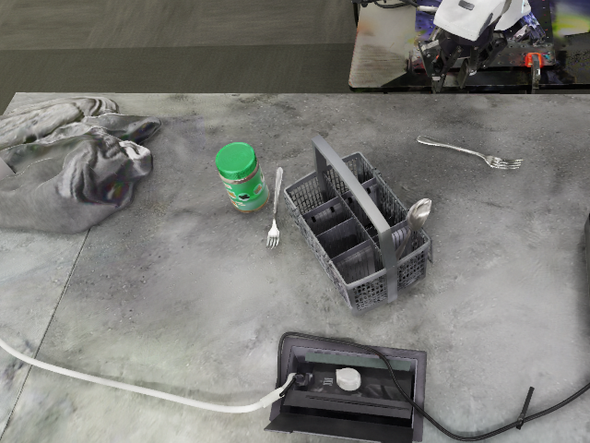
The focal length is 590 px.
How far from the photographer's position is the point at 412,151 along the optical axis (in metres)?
1.14

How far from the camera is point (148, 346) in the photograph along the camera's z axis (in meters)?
1.00

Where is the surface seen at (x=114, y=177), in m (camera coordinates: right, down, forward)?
(-0.365, -0.089, 1.193)

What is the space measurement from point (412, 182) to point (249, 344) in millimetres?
422

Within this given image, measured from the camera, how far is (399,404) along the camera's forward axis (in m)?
0.88

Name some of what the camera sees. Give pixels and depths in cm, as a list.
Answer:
- grey cloth [69,142]: 120.6 cm
- silver fork [492,161]: 108.8 cm
- peanut butter jar [256,196]: 108.3 cm
- grey cutlery basket [343,228]: 95.1 cm
- black power cord [520,422]: 82.3 cm

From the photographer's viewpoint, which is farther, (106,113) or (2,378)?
(106,113)

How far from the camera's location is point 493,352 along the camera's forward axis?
897 mm

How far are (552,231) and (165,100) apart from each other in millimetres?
859

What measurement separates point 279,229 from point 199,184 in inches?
8.24

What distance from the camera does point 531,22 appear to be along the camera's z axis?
132.2 cm

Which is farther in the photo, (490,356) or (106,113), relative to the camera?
(106,113)

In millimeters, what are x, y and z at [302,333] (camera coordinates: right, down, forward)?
(13, 182, 958)

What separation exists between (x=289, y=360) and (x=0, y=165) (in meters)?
0.73

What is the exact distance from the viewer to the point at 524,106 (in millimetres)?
1151

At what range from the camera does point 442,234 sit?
1.02m

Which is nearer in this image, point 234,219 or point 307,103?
point 234,219

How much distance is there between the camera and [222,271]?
106.0 centimetres
